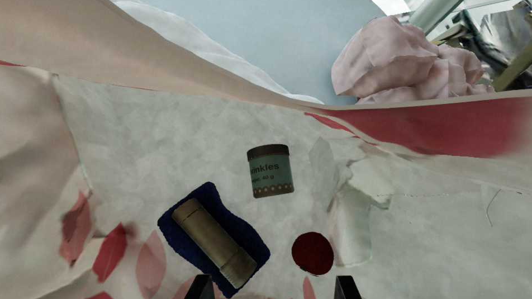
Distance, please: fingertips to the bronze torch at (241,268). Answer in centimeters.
7.8cm
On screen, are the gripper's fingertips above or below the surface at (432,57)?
below
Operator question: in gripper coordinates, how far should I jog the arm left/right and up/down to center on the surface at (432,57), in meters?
right 0.173m, up 0.147m
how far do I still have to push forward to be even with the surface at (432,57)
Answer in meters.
0.152m
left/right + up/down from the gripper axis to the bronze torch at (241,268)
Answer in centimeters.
left 3.4cm, down 4.8cm
